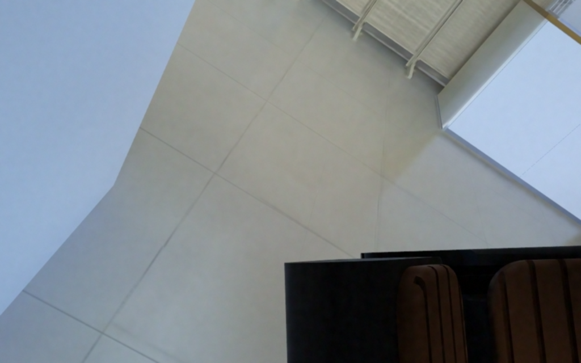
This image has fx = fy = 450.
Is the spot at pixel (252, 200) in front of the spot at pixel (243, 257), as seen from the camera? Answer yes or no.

no

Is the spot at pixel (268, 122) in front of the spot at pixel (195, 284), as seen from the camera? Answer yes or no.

no

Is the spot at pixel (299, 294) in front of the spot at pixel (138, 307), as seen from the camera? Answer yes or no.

yes

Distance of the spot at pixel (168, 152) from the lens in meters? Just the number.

1.296

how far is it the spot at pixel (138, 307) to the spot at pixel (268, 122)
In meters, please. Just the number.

0.963

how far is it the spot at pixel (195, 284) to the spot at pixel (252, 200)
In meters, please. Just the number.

0.379

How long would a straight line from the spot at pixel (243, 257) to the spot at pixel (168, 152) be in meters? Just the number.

0.384

